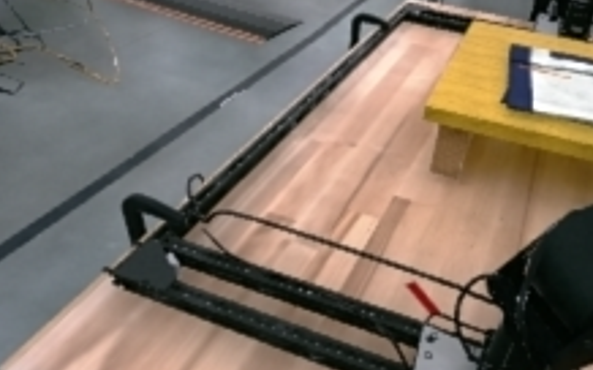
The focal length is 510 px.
The spot at (363, 199) or the yellow wooden platform at (477, 55), which one's closer?
1. the spot at (363, 199) 2. the yellow wooden platform at (477, 55)
1. the spot at (363, 199)
Can you estimate how far the spot at (322, 357) is from the yellow wooden platform at (477, 55)?
1. 104.2 centimeters 2. 53.9 centimeters
2. 53.9 centimeters
Now find how far the spot at (561, 134) is from the spot at (363, 199).
1. 14.0 centimeters 2. 25.2 centimeters
2. 25.2 centimeters
How much distance separates the camera from the spot at (368, 276)?
1. 100.2 centimeters 2. 54.3 centimeters 3. 29.5 centimeters
2. 54.3 centimeters
Tell me the distance between the camera and the spot at (289, 164).
1. 27.3 centimeters 2. 16.8 centimeters 3. 71.7 centimeters 4. 44.2 centimeters
3. 71.7 centimeters
What's the depth of the spot at (322, 357) in this frame?
1. 90.1 centimeters 2. 45.2 centimeters
2. 45.2 centimeters
